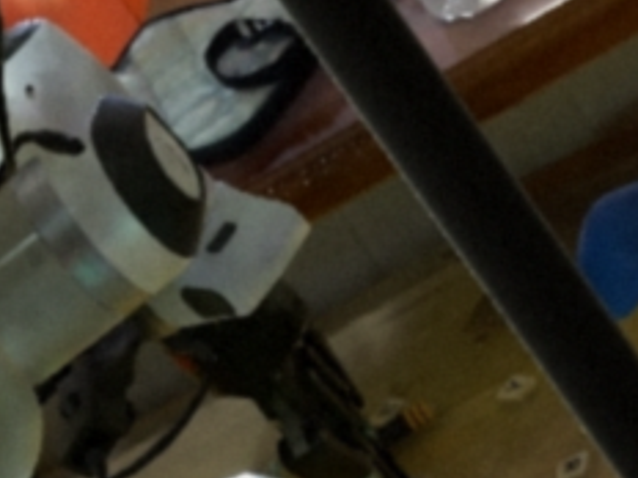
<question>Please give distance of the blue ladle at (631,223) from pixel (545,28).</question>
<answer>0.9 ft</answer>
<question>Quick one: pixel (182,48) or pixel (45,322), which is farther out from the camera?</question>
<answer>pixel (182,48)</answer>
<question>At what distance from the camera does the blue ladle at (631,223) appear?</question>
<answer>7.3 ft</answer>
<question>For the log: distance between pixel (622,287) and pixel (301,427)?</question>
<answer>0.7 ft</answer>
